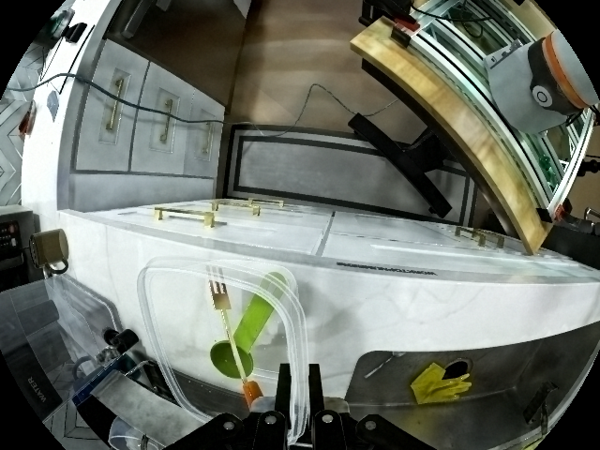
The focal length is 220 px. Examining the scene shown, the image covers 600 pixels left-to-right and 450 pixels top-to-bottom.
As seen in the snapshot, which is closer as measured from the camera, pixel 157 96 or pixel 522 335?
pixel 522 335

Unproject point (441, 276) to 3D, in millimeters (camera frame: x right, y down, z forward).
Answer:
(140, 51, 187)

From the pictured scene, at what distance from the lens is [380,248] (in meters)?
0.358

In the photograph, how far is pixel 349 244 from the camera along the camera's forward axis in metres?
0.354

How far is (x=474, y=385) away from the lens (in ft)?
1.330

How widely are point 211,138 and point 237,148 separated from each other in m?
0.209

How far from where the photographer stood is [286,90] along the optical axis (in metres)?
1.059

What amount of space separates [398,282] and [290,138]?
1038mm

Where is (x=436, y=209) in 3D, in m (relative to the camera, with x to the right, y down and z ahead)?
(0.623, -0.071, 0.890)

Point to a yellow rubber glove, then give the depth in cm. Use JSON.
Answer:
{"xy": [430, 389], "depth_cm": 42.3}

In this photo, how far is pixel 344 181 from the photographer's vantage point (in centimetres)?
106.7

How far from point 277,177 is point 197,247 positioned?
94.8 cm

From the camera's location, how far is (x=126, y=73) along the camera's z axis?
401mm

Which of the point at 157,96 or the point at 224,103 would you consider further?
the point at 224,103

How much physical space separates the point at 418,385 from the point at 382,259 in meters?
0.463

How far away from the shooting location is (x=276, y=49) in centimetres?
102.8

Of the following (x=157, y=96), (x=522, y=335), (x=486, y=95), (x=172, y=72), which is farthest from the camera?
(x=172, y=72)

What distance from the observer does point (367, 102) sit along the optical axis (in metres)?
0.995
